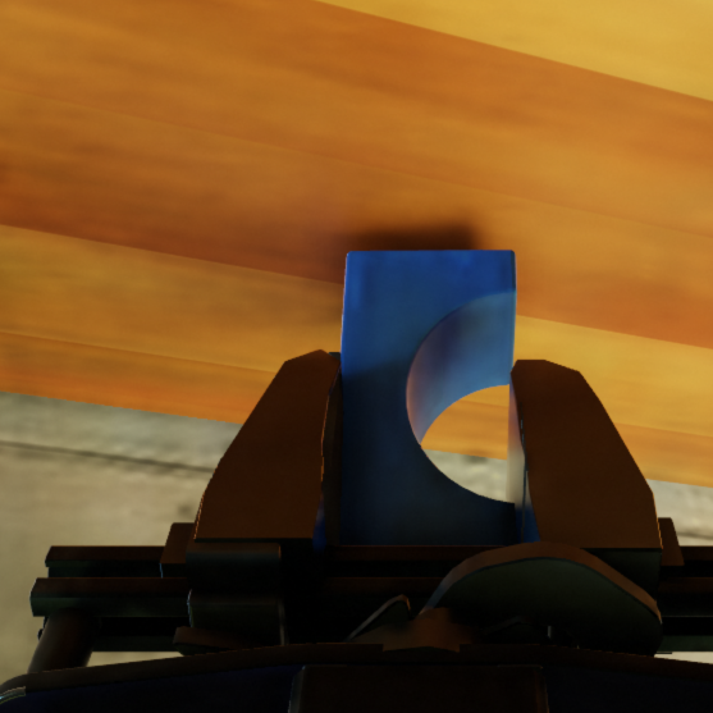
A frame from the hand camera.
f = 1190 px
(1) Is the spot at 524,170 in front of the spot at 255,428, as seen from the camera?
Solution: No.
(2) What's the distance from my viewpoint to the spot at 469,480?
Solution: About 27.1 centimetres.
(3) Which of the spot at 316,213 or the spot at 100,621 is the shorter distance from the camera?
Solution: The spot at 100,621.
